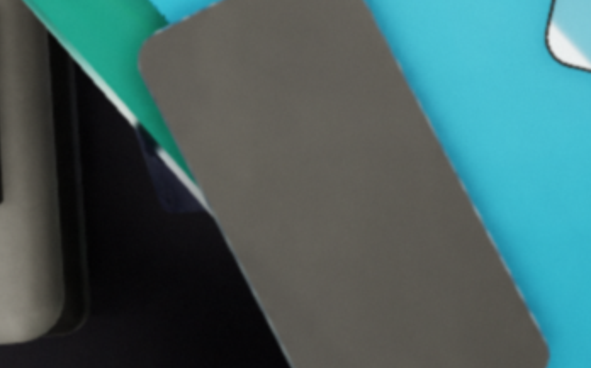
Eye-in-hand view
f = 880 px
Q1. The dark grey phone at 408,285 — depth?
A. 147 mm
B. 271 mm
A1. B

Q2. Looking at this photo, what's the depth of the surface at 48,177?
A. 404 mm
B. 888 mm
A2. B

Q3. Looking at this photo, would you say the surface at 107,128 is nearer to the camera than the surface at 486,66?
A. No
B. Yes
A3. A

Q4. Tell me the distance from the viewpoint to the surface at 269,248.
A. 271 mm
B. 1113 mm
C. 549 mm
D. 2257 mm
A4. A

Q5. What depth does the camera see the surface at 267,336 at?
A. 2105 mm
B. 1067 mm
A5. B

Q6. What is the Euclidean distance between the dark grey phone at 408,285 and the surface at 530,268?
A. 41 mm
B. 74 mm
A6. A

